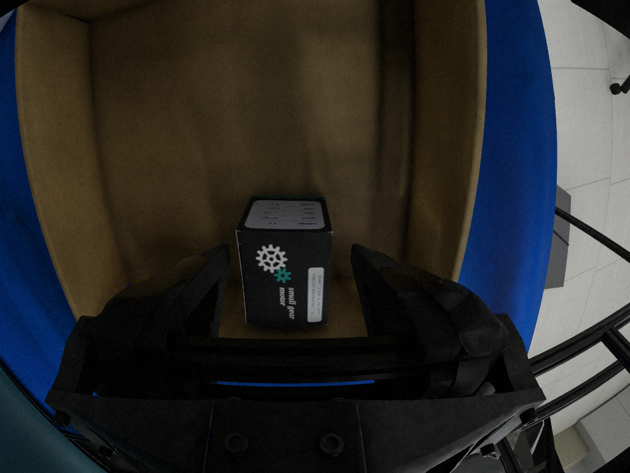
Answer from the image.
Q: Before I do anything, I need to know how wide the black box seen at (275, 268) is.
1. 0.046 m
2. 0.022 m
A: 1
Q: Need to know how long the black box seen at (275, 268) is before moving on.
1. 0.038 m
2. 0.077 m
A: 2
